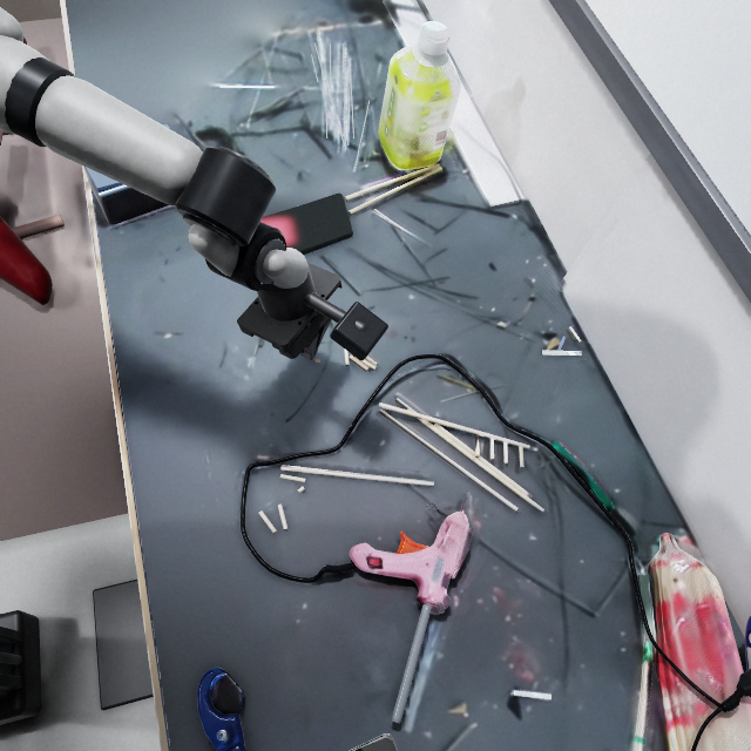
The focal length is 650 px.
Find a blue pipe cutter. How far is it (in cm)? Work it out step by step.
Pixel: (223, 694)
Edges: (198, 711), (240, 708)
Size in the image = sqrt((240 - 198)**2 + (711 - 708)**2) = 42 px
True size ~ 3.8 cm
Depth = focal length * true size / size in the image = 650 * 3.8 / 42 = 58.8 cm
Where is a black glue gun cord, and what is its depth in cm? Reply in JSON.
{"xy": [257, 556], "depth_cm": 67.8}
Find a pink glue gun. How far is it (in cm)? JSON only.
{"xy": [410, 556], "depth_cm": 67.3}
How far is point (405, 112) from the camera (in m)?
0.853
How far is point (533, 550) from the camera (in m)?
0.713
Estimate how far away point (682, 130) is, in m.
0.639
